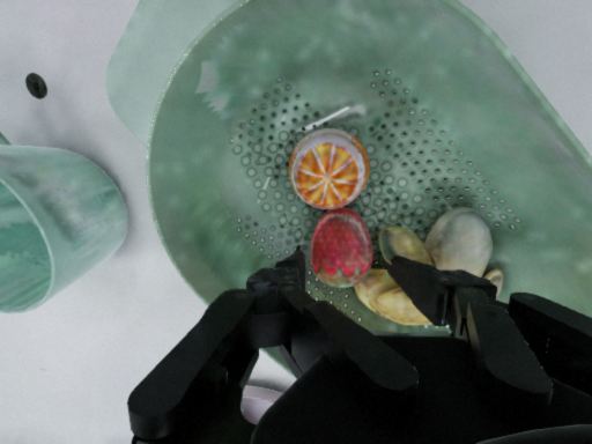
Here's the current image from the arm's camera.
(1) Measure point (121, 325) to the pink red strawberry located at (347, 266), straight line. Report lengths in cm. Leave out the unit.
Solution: 28.6
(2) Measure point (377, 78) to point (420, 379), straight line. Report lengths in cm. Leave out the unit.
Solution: 16.4
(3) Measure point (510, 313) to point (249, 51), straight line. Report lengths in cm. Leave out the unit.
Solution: 16.5
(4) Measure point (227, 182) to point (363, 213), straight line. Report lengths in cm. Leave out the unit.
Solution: 11.2
